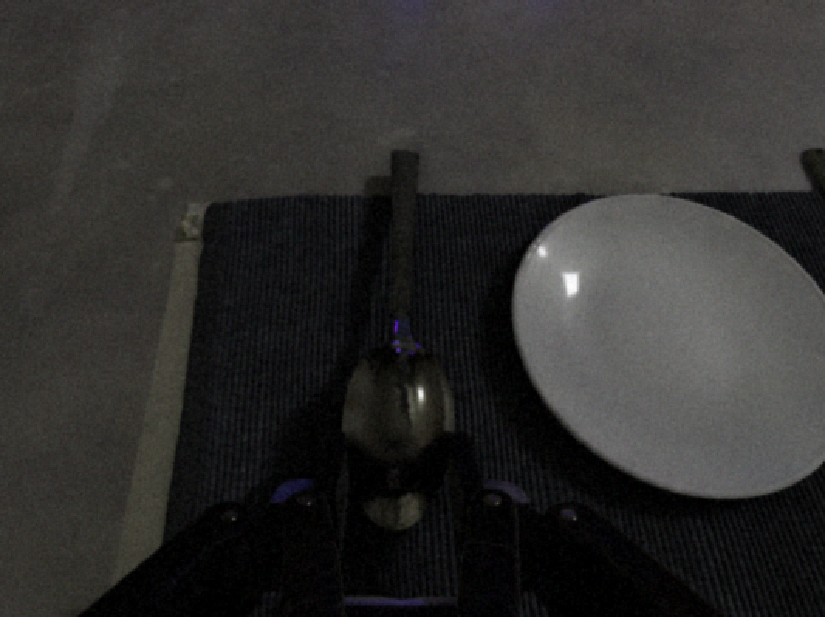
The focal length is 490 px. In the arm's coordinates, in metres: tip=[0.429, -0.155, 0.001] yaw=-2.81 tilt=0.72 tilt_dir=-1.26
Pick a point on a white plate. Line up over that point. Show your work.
White plate: at (732, 378)
Going straight down, the gripper lands at: (397, 462)
Gap right in the image ≈ 0.142 m
Gap up in the image ≈ 0.034 m
Image right, in the arm's axes = (cos(yaw), sin(yaw)) = (cos(-2.81), sin(-2.81)) = (-0.946, -0.326)
Image up, in the arm's axes = (-sin(yaw), cos(yaw)) = (0.326, -0.946)
Move = gap right × image right + gap up × image up = 0.142 × (-0.946, -0.326) + 0.034 × (0.326, -0.946) = (-0.123, -0.078) m
Goal = tip + move = (0.429, -0.155) + (-0.123, -0.078) = (0.306, -0.233) m
Length of the move = √((-0.123)² + (-0.078)²) = 0.146 m
Lined up before moving (within 0.02 m)? 0.146 ≥ 0.02, so no
